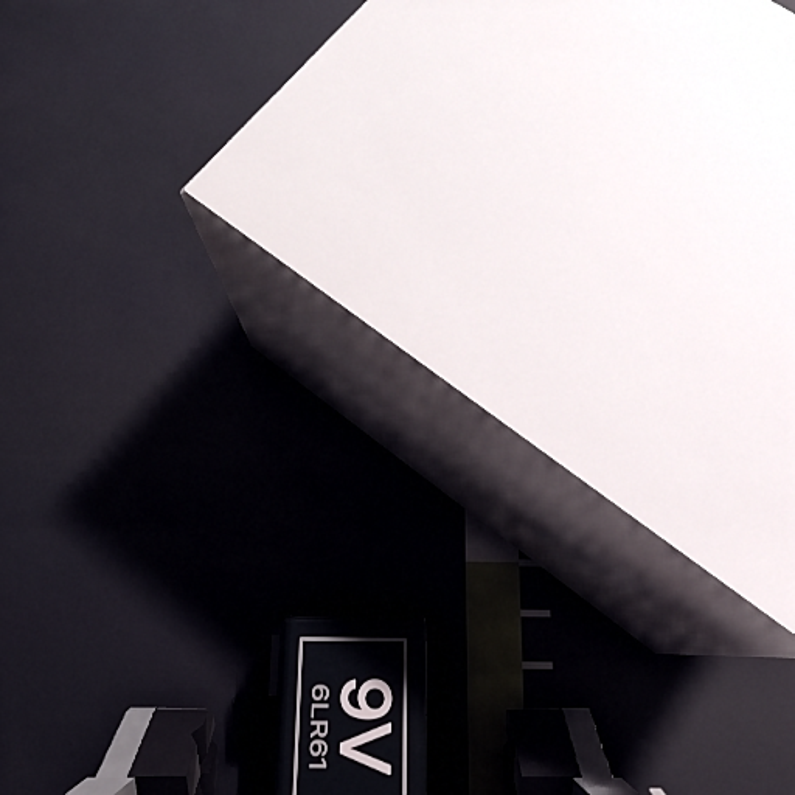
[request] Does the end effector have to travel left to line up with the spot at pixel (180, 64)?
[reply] yep
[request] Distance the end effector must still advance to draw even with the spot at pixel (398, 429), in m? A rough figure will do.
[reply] 0.02
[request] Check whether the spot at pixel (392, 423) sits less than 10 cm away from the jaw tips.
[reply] yep
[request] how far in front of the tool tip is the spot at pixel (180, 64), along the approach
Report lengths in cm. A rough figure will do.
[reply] 10
